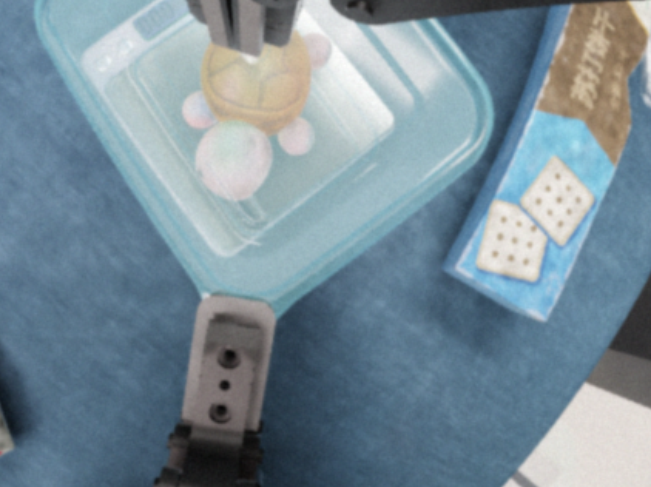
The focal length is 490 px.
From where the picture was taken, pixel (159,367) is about 8.7 in away.
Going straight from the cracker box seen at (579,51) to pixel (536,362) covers 6.3 in.
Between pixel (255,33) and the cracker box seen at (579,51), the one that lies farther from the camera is the cracker box seen at (579,51).
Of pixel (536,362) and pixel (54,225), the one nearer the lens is pixel (54,225).
